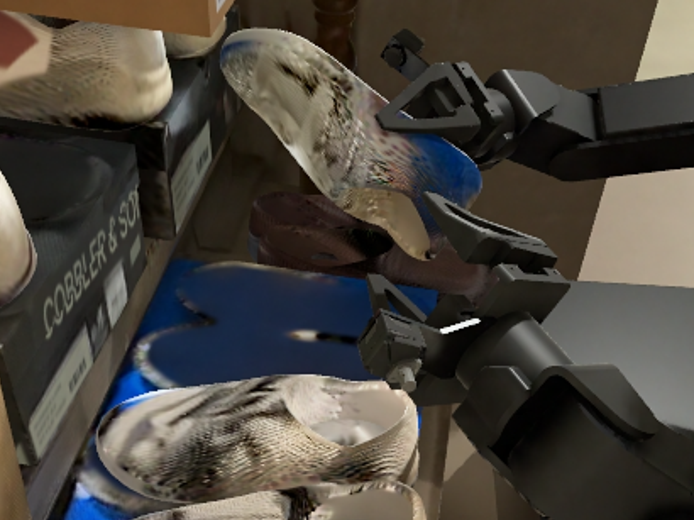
Euclidean the black shoe box at (121, 276)–the spot at (329, 94): 20.8 cm.
line length the spot at (276, 507) to the spot at (440, 85): 34.9 cm.
farther from camera (the spot at (449, 370) vs the spot at (440, 85)): The spot at (440, 85).
the spot at (244, 292) distance from the spot at (2, 46): 30.8 cm.
